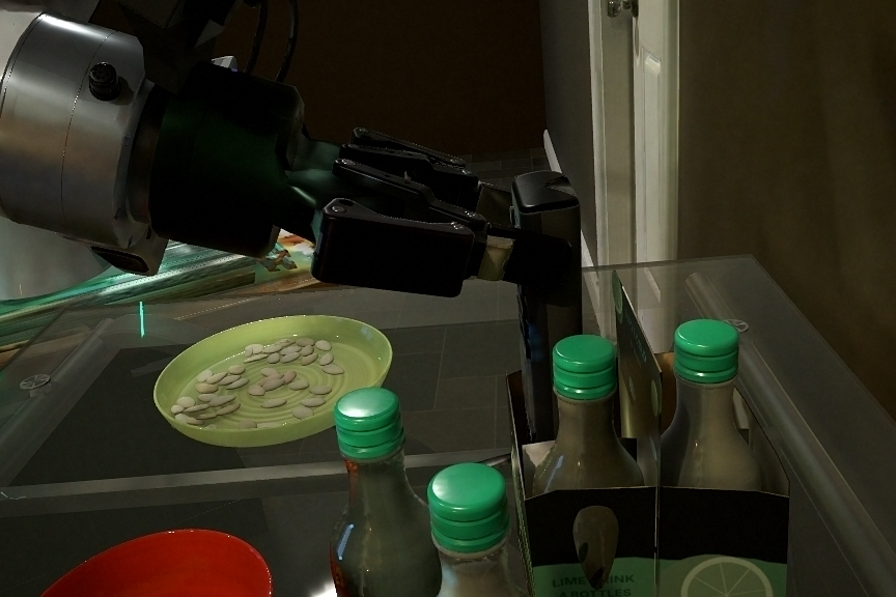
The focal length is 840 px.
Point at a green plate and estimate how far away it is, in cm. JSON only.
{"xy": [347, 350], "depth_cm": 71.3}
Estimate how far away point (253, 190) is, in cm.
32.7
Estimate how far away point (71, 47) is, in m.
0.318
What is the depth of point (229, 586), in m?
0.438
